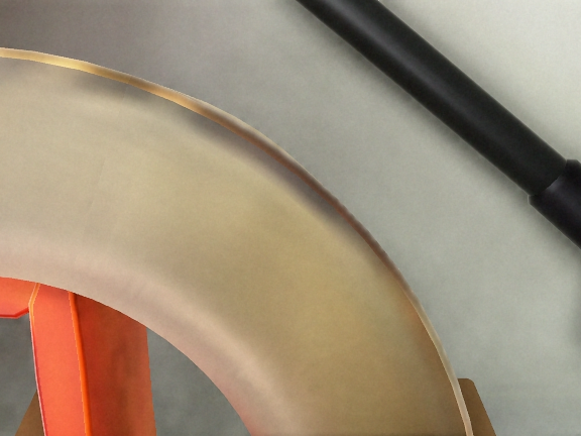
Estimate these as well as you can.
1. How far away from the viewer does the black power washer nozzle located at (579, 221) sit? I need it in inches. A rough figure will do. Return JSON.
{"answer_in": 6}
2. How far away from the viewer does the spot at (156, 402) sit? I need it in inches. A rough figure will do. Return JSON.
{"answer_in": 7}
3. How far away from the viewer does the spot at (420, 251) sit? I need it in inches. A rough figure will do. Return JSON.
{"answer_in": 7}
4. How far away from the viewer does the spot at (261, 143) sit? I need it in inches. A rough figure will do. Return JSON.
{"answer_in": 3}
